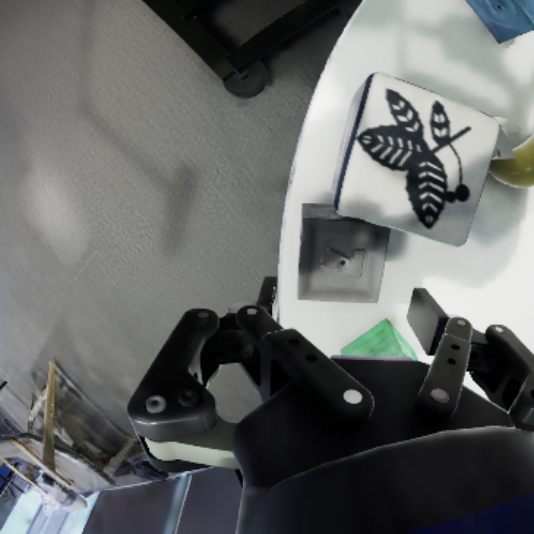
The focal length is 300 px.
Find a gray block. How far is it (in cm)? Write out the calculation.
Pixel: (348, 269)
Edges: (298, 251), (385, 256)
Size in the image = sqrt((385 - 298)^2 + (256 - 251)^2) = 87 px
Actual size: about 5.5 cm
Distance = focal length * actual size / size in the image = 300 * 5.5 / 87 = 19.0 cm
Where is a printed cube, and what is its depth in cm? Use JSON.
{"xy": [403, 157], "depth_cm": 13.2}
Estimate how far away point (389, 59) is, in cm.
17.6
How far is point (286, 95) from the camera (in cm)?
82.6
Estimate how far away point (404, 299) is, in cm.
24.8
